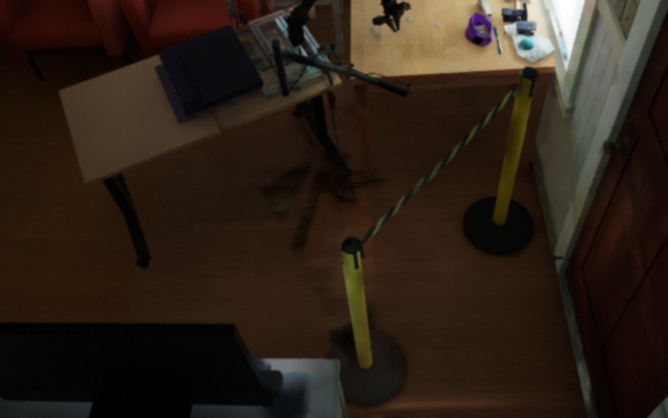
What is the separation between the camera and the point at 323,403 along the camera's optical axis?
2.213m

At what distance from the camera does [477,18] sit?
298.3 centimetres

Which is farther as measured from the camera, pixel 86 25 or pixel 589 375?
pixel 86 25

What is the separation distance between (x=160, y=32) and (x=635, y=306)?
2829 millimetres

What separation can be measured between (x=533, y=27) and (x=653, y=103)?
1.051 m

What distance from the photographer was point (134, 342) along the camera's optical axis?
1786mm

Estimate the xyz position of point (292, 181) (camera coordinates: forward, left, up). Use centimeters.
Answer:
(352.3, 22.6, 15.2)

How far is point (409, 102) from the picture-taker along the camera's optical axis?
3782 mm

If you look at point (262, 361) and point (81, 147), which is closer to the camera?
point (262, 361)

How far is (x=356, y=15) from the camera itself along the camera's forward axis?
3.135 m

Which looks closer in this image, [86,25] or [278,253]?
[278,253]

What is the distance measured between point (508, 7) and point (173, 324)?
2.223 metres

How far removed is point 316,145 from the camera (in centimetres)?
365.7

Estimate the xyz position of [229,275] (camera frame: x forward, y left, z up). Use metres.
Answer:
(3.211, 0.525, -0.332)

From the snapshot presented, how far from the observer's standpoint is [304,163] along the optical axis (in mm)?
3589

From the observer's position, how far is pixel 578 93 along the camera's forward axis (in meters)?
2.647

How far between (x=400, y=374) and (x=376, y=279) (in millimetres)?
502
